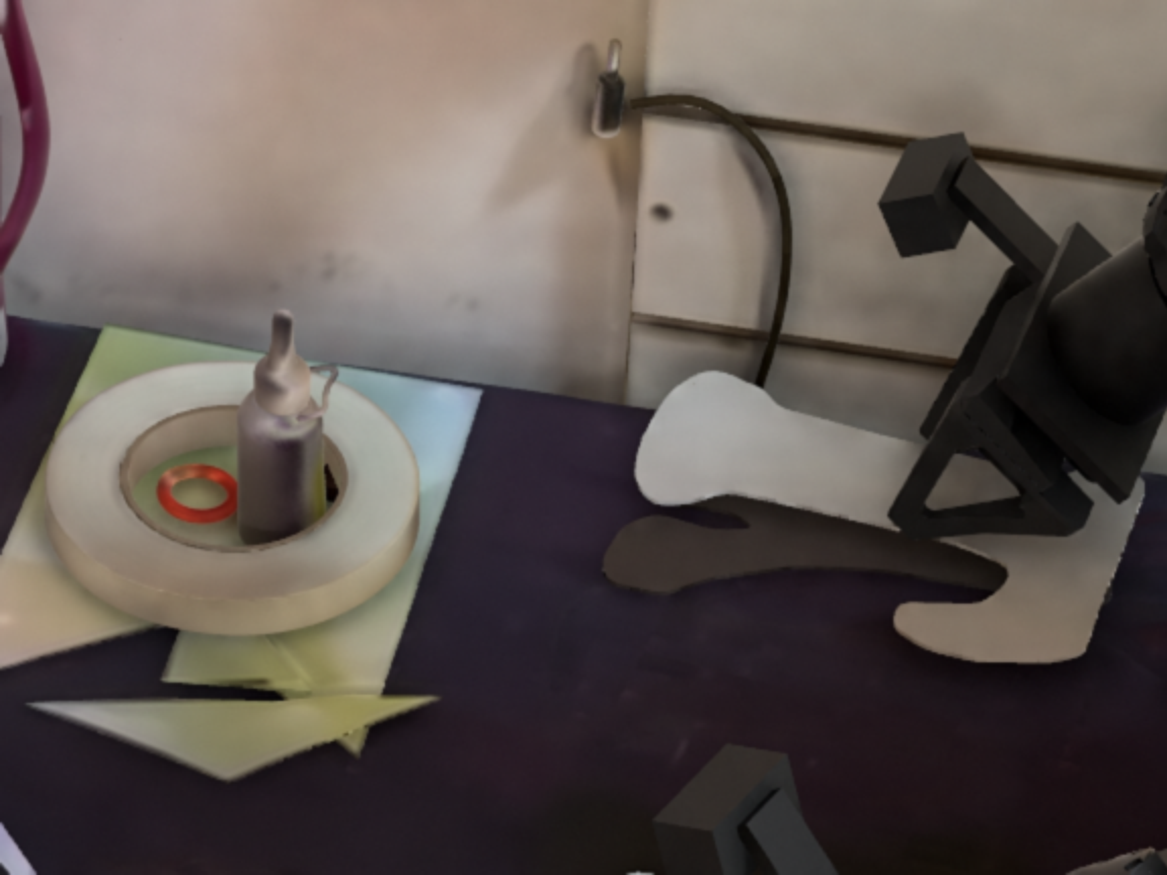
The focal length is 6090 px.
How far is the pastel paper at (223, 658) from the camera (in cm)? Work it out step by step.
Real size ~ 4.4 cm
Edges: (170, 654), (289, 664)
Size in the image = sqrt((289 - 170)**2 + (664 - 654)**2) = 119 px
Distance from the camera = focal length * real size / size in the image = 6090 * 4.4 / 119 = 225.2 cm
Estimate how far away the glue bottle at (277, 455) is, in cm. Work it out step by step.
Real size ~ 3.2 cm
Edges: (237, 455), (323, 455)
Size in the image = 323 - 237 = 86 px
Distance from the camera = focal length * real size / size in the image = 6090 * 3.2 / 86 = 226.6 cm
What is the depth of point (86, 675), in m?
2.214
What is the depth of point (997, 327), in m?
2.245
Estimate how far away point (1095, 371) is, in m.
2.206
